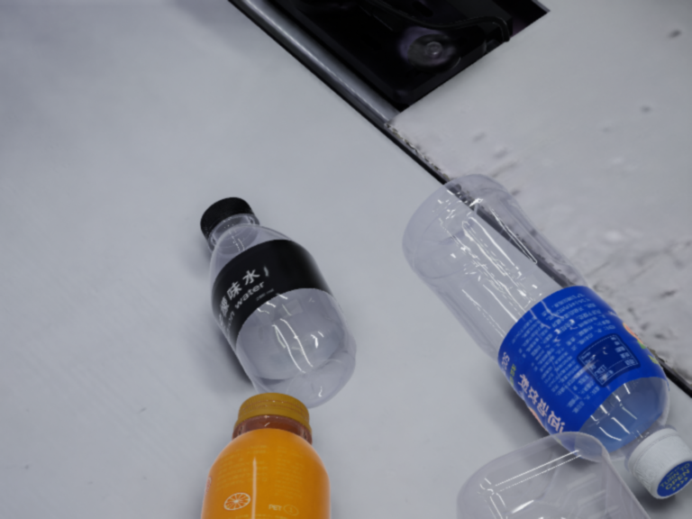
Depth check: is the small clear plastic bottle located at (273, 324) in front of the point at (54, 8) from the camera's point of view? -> yep
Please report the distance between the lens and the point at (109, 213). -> around 1.57 meters
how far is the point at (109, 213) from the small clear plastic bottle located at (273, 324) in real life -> around 0.18 meters
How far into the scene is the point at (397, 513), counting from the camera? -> around 1.43 meters
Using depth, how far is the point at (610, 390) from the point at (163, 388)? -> around 0.25 meters
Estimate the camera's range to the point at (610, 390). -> around 1.40 meters
